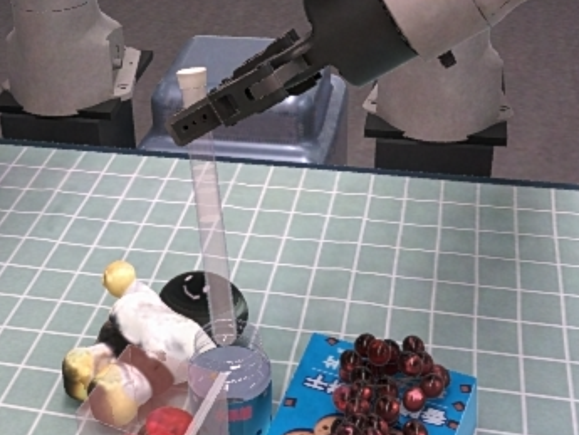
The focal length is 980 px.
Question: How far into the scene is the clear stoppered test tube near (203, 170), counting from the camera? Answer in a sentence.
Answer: I'd say 689 millimetres.

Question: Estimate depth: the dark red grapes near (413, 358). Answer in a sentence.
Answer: The dark red grapes near (413, 358) sit about 744 millimetres away.

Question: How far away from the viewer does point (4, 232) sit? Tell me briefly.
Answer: 1044 millimetres or so.

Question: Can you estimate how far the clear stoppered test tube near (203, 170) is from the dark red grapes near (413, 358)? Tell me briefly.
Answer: Around 212 millimetres, point to point.

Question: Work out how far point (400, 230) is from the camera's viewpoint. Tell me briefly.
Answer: Roughly 1045 millimetres.

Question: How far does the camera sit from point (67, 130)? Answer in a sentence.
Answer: That's 1273 millimetres.

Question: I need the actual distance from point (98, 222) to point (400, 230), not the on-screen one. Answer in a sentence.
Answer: The distance is about 326 millimetres.

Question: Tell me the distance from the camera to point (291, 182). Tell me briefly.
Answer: 1127 millimetres or so.

